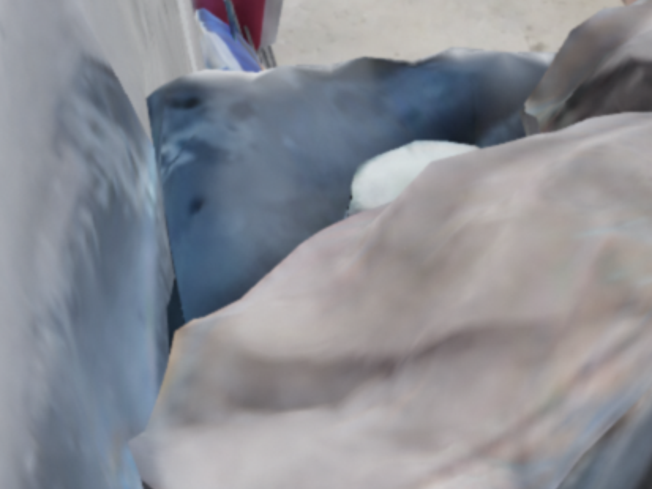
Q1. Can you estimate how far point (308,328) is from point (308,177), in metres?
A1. approximately 0.056 meters

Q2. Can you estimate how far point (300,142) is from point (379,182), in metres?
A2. approximately 0.026 meters

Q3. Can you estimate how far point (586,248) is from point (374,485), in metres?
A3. approximately 0.039 meters

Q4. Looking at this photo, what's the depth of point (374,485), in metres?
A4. approximately 0.128 meters

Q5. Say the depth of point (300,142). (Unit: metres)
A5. approximately 0.199 meters

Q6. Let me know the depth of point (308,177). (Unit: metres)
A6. approximately 0.197 meters

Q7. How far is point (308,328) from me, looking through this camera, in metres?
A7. approximately 0.147 meters

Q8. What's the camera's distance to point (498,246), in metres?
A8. approximately 0.131 meters

